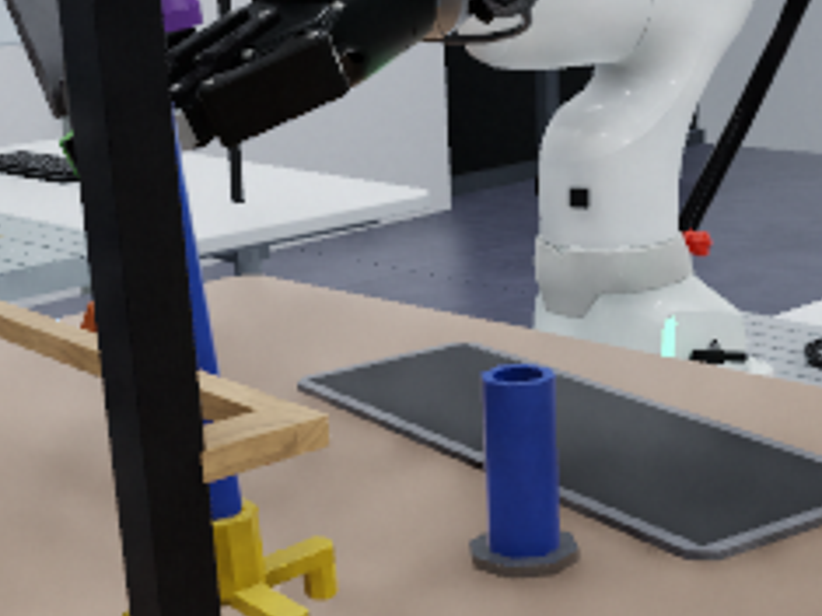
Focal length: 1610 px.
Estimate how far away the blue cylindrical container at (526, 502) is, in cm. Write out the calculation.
True size ≈ 9.2 cm
Opposite edges: (524, 364), (524, 577)
Size in the image = 577 - 364 = 213 px
Distance from the camera = focal length × true size / size in the image = 1610 × 9.2 / 213 = 69.5 cm
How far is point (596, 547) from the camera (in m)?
0.717
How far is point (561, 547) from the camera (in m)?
0.703
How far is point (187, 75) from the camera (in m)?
0.686
